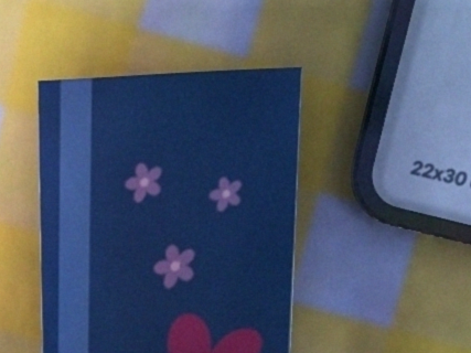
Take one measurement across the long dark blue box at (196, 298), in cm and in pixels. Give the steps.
Real size: about 5.0 cm
Edge pixels: (40, 298), (292, 298)
Apparent size = 292 - 40 = 252 px
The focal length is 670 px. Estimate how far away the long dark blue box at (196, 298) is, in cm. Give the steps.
Distance = focal length * real size / apparent size = 670 * 5.0 / 252 = 13.3 cm
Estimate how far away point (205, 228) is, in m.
0.13
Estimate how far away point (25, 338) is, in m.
0.17
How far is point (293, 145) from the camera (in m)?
0.13
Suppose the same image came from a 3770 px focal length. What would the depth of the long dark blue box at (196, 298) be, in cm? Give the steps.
Distance = focal length * real size / apparent size = 3770 * 5.0 / 252 = 74.8 cm
